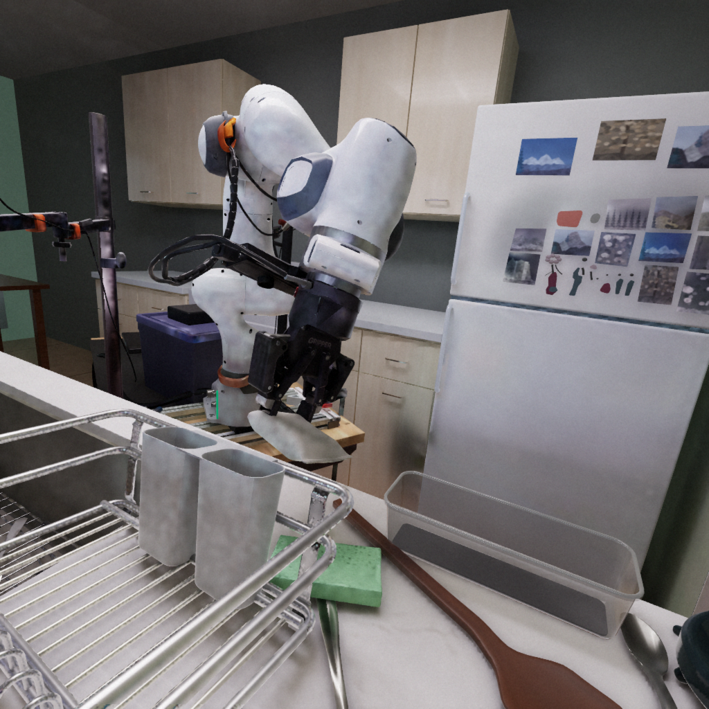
Is the brown spatula seen at (529, 689) or the metal spoon seen at (325, 611) the nearer one? Tell me briefly. -> The brown spatula, it seems.
I want the one farther from the camera, the clear rectangular container seen at (478, 534) or the gray utensil holder seen at (219, 480). Answer in a sentence. -> The clear rectangular container is further.
Would the point at (245, 154) be farther from the viewpoint than the point at (299, 222)? Reply YES or NO. -> YES.
closest to cam between the point at (156, 485) and the point at (283, 298)? Answer in a sentence. -> That would be the point at (156, 485).
Which would the camera see as farther away: the point at (379, 458) or the point at (10, 633)? Tell me briefly. -> Looks like the point at (379, 458).
What's the camera depth reading for the point at (611, 699)? Give it in mm. Answer in a sentence. -> It's 291 mm away.
